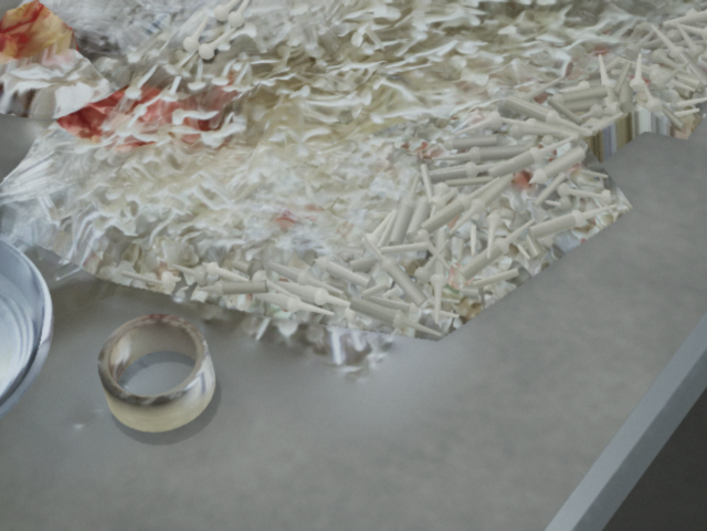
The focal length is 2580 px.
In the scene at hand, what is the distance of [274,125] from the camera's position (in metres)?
2.365

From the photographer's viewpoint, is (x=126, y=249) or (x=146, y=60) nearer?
(x=126, y=249)

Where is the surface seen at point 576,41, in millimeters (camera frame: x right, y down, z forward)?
(208, -209, 2415)

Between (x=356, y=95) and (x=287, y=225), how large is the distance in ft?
0.534

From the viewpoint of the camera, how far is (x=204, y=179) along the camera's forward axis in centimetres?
234.4

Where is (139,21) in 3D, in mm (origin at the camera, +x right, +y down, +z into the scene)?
(-208, -237, 2514)

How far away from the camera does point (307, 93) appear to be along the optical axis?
2384mm

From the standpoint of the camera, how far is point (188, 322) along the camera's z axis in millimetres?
2233

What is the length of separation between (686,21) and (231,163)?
1.474 ft

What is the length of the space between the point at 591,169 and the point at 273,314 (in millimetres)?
313

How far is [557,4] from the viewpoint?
246.1cm

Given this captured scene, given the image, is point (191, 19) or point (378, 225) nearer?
point (378, 225)

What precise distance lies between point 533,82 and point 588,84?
5.1 centimetres

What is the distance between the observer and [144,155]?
2.385 meters

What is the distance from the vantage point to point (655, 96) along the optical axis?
2356 mm

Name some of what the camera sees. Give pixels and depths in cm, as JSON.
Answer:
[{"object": "red cloth", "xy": [128, 125], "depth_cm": 242.2}]

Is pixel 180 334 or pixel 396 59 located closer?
pixel 180 334

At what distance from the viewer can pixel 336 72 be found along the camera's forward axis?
2416mm
